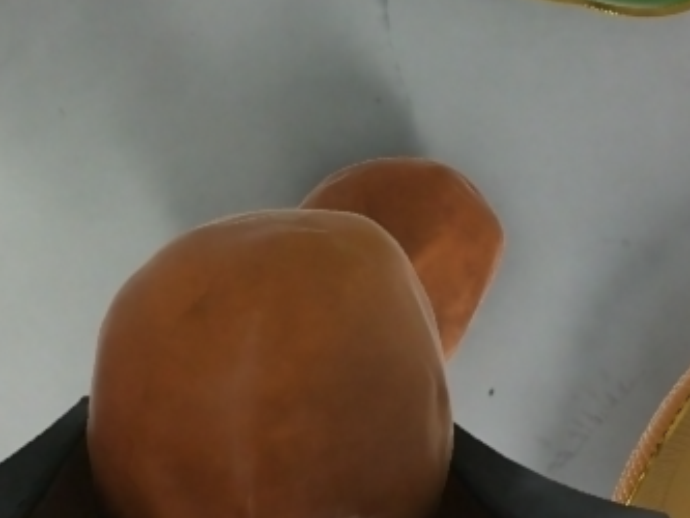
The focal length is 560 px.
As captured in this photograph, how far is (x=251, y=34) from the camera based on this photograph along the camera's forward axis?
0.18 m

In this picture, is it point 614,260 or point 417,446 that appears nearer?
point 417,446

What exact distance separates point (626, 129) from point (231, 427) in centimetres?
22.0

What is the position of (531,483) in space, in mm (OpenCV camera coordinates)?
(29, 32, 76)

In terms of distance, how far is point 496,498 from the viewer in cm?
7.2

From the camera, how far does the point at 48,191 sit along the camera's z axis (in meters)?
0.18

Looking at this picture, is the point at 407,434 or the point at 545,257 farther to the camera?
the point at 545,257

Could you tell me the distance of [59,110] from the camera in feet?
0.57

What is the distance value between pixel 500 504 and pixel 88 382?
6.62 inches

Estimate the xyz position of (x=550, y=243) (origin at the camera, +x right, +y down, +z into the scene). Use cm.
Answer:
(8.3, -0.7, 21.5)

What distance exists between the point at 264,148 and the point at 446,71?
74mm

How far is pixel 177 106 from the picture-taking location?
0.18 m

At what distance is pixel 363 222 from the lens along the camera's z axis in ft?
0.26

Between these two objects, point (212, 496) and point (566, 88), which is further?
point (566, 88)

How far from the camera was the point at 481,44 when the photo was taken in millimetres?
200

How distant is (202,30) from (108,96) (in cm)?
4.1

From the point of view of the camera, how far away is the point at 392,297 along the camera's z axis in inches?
2.78
